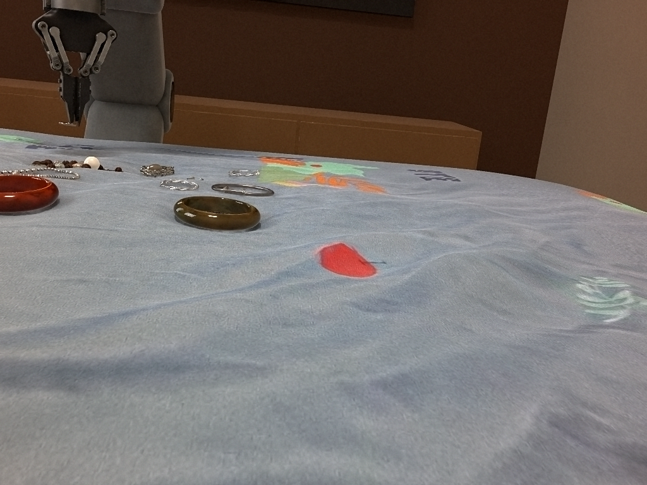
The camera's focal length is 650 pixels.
**Question:** How far are the glossy brown bangle at [239, 212] and the thin silver bangle at [229, 191] from each other in inches? A rough figure will do. Leave out the unit.
**Answer:** 4

**Question:** So is the glossy brown bangle at [239, 212] further from the camera than 50 in, would you say?
**Answer:** No

**Question:** Measured from the camera, is the silver beaded necklace at [4, 173] farther than the silver metal jewelry at [150, 168]?
**Answer:** No

**Question:** camera to the reddish-brown bangle at [36, 189] distance pls
Report lengths in inches. A rough figure will do. Leave out the unit.
**Answer:** 24

